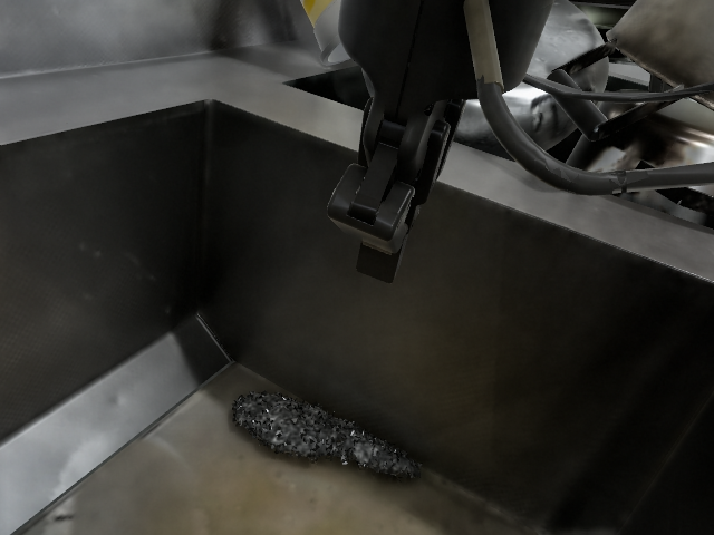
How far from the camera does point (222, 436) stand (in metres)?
0.47

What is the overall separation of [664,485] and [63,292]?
1.350ft

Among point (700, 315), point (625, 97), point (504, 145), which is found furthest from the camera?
point (700, 315)

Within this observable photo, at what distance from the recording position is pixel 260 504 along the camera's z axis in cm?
42.4

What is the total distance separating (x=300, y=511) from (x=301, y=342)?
0.14 meters

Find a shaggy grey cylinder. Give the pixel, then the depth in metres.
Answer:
[276,424], 0.468 metres

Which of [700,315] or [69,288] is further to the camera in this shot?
[69,288]

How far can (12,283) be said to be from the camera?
1.161 ft

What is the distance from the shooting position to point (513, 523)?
456 millimetres

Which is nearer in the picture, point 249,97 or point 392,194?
point 392,194

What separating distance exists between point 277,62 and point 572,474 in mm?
454

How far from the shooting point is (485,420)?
0.44m

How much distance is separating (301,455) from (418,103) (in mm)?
336

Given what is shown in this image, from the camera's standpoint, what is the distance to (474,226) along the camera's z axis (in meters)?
0.38

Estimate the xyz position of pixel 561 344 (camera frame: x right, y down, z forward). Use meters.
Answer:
(0.136, 0.052, 0.383)

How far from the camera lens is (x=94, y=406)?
44.1cm

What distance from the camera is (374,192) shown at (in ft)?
0.70

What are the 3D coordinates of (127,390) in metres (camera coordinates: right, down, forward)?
(-0.185, 0.099, 0.464)
